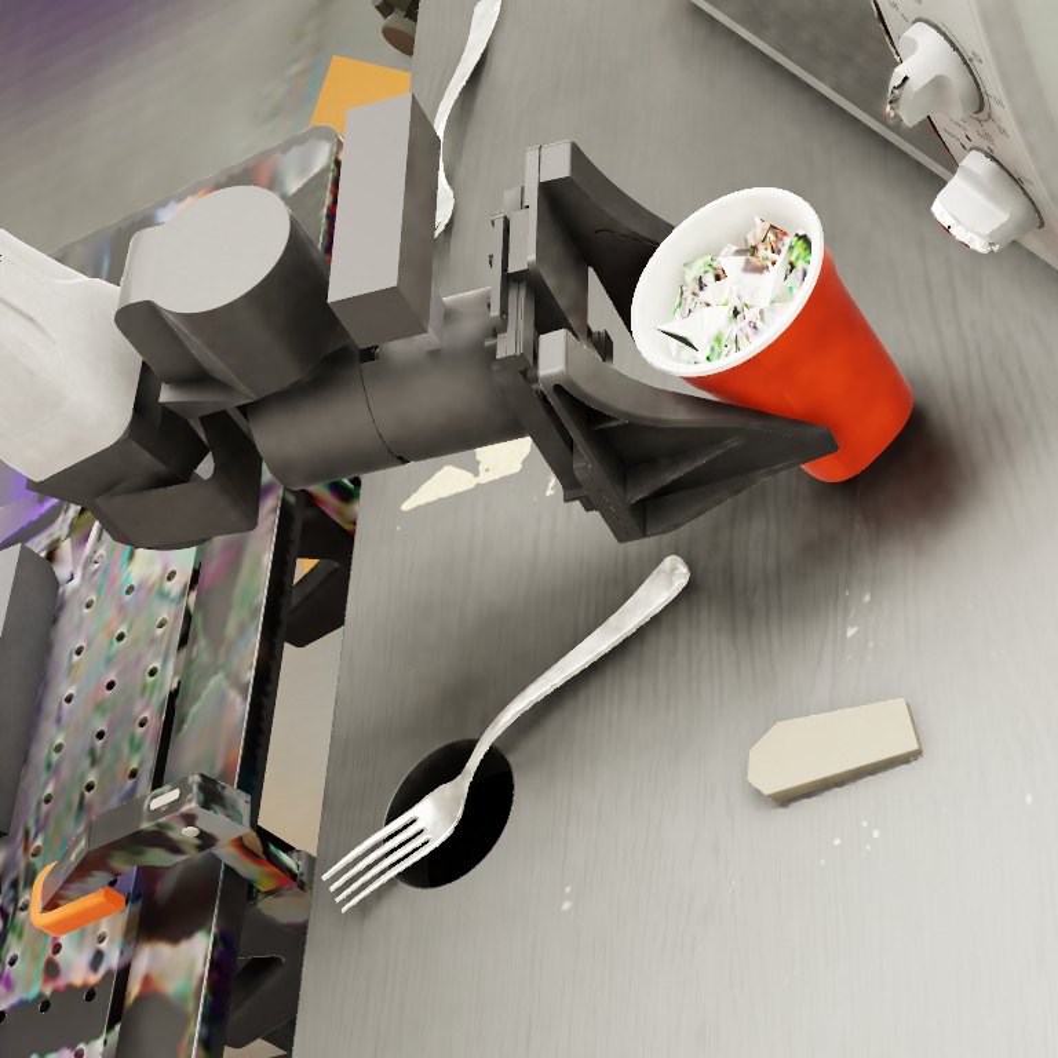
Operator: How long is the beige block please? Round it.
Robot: About 0.06 m, I think.
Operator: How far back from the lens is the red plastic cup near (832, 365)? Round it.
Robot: About 0.85 m.
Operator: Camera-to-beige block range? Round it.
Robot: Maybe 0.84 m.
